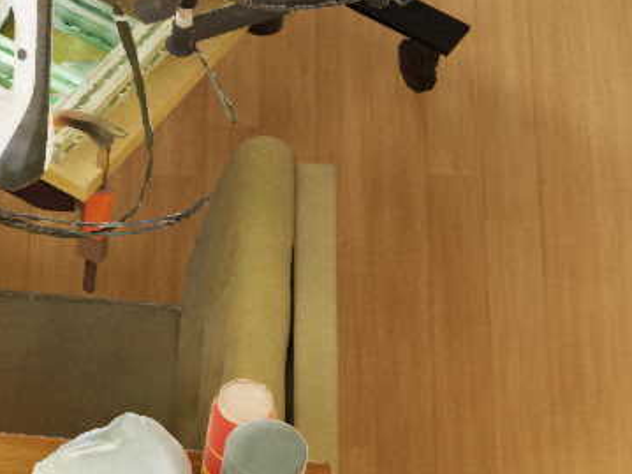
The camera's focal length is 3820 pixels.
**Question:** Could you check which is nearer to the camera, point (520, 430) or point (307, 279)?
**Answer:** point (307, 279)

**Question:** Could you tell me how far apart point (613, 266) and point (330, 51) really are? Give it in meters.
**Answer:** 0.58

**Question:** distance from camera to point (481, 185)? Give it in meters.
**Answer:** 5.67

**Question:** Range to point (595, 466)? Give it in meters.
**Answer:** 5.32

